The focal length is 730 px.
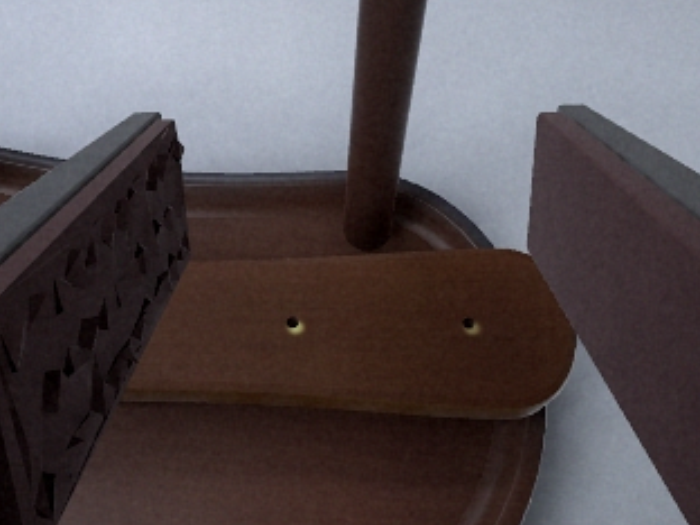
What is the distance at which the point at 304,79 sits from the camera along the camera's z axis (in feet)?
0.864

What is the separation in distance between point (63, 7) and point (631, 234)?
26.4 centimetres

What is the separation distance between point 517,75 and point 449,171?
0.164 feet

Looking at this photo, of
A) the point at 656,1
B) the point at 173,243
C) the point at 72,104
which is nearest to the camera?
the point at 173,243

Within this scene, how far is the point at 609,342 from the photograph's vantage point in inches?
2.69

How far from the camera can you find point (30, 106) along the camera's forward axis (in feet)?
0.836

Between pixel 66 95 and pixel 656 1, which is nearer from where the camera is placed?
pixel 66 95

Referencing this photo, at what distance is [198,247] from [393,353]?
0.072 m

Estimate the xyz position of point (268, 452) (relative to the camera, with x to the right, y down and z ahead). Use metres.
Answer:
(-0.022, 0.052, 0.199)

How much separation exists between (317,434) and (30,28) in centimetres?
18.4

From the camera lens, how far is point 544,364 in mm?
190

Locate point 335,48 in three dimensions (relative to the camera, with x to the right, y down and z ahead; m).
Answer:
(-0.005, -0.080, 0.269)

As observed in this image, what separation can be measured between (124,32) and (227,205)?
91 millimetres

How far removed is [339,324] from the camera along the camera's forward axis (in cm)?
19.2

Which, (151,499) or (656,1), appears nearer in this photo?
(151,499)

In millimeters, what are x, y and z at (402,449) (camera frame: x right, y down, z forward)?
(15, 52, 201)

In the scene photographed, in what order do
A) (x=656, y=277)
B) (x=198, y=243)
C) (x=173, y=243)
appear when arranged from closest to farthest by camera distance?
(x=656, y=277)
(x=173, y=243)
(x=198, y=243)

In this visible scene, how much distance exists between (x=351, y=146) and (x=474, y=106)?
85 millimetres

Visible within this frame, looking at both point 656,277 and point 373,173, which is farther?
point 373,173

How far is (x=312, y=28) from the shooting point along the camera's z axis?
27.2 centimetres

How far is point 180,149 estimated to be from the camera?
0.092 m

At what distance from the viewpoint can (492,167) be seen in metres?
0.252

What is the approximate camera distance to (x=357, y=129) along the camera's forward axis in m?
0.185
